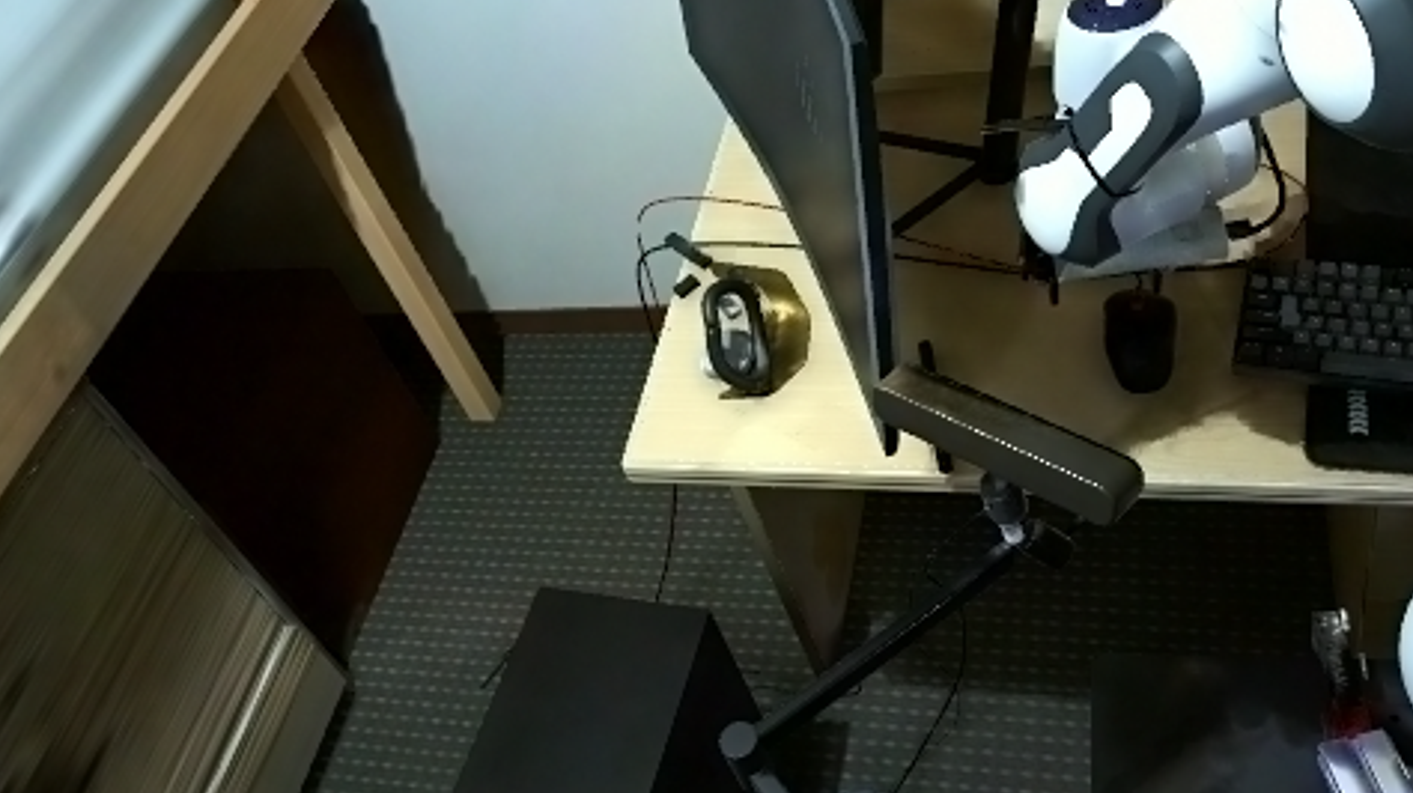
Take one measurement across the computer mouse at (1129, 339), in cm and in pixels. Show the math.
Physical size ≈ 6.6 cm
Endpoints: (1103, 339), (1176, 339)
Apparent size = 1176 - 1103 = 73 px
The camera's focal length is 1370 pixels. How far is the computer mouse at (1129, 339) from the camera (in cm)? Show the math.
Depth = focal length * physical size / apparent size = 1370 * 6.6 / 73 = 123.9 cm
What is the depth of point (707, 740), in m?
1.584
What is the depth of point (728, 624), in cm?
210.2
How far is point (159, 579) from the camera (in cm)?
178.0
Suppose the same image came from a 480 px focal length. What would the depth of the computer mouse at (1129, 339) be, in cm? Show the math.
Depth = focal length * physical size / apparent size = 480 * 6.6 / 73 = 43.4 cm
